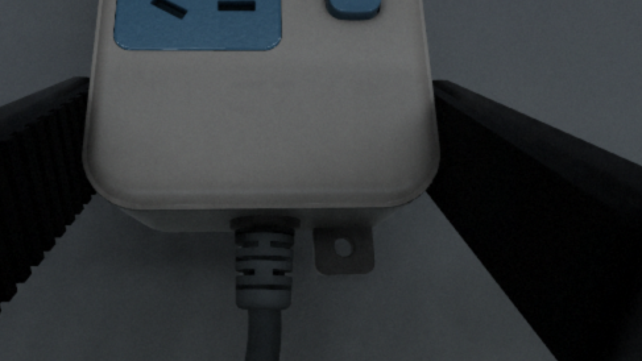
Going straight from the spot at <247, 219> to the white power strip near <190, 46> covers 37 mm.
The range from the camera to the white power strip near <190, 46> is 87 mm.
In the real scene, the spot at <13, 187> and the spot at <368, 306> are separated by 130 mm, point to point.
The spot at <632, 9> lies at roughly 257 mm from the camera.
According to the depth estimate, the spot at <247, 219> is 87 mm from the camera.
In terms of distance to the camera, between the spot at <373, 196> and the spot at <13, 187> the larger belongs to the spot at <373, 196>.
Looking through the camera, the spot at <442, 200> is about 88 mm away.
